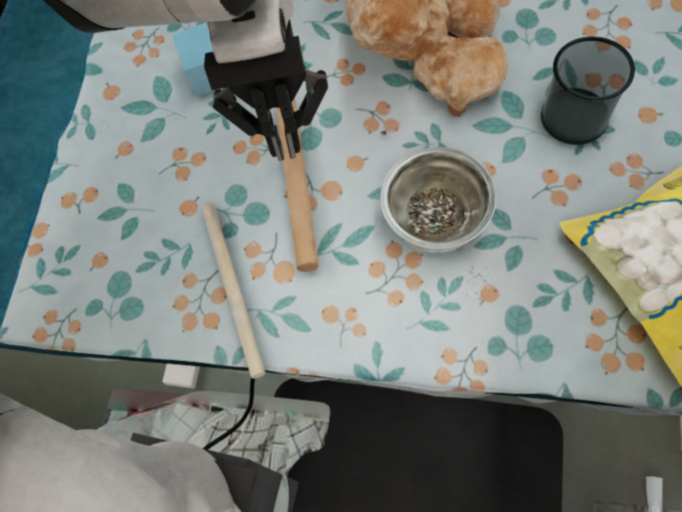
Need depth of the silver metal bowl at x=450, y=172 from the camera. I need it in cm. Answer in JSON.
=> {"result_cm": 81.9}
Say whether pixel x=463, y=294 is located less than 30 centimetres from the camera that shot this. Answer in JSON.
=> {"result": false}
Let me know the depth of pixel x=482, y=414. I need it in cm. Answer in JSON.
=> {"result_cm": 127.6}
Is the black cable at x=232, y=429 more distant from the camera than 130 centimetres? Answer in JSON.
=> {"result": false}
I'd like the distance from the camera to the black cup at x=601, y=76. I need it in cm. Answer in JSON.
=> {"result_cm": 83.3}
Find the depth of the thin pale wooden stick at x=234, y=299. I need it in cm. Answer in JSON.
=> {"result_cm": 79.4}
How far back from the lens is pixel x=667, y=14 in cm? Answer in JSON.
=> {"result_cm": 91.2}
What's the range from the camera to pixel x=364, y=180 in cm? Answer in JSON.
=> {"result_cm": 86.0}
